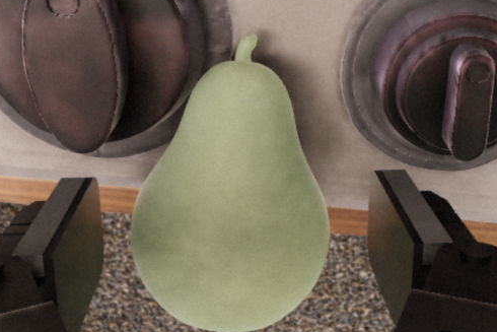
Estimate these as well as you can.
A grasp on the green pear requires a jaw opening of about 3.8 cm.
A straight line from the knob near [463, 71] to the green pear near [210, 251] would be 5.9 cm long.
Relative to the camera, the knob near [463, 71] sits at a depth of 13.7 cm.
